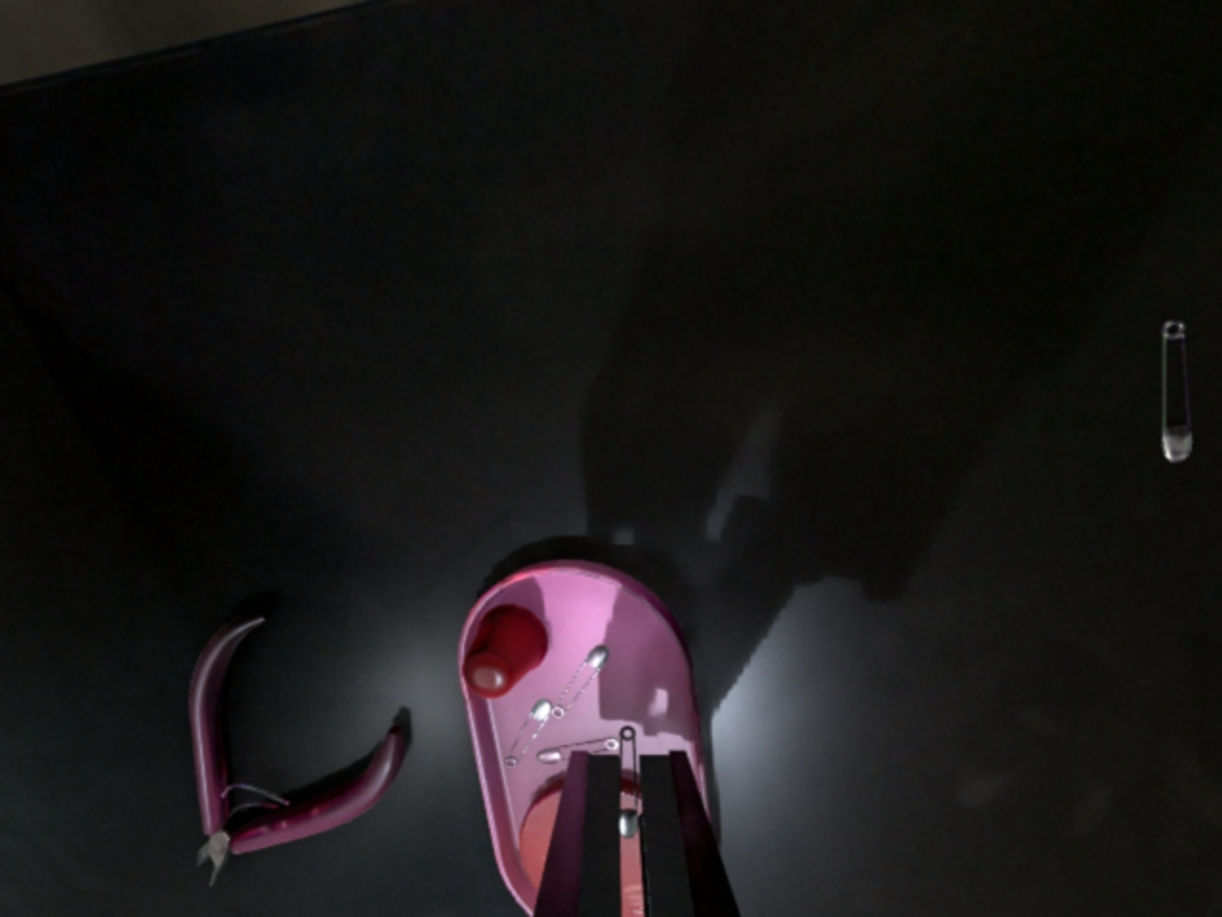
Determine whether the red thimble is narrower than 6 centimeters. yes
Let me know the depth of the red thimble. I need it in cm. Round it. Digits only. 15
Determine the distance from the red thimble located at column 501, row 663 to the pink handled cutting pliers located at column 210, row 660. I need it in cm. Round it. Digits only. 10
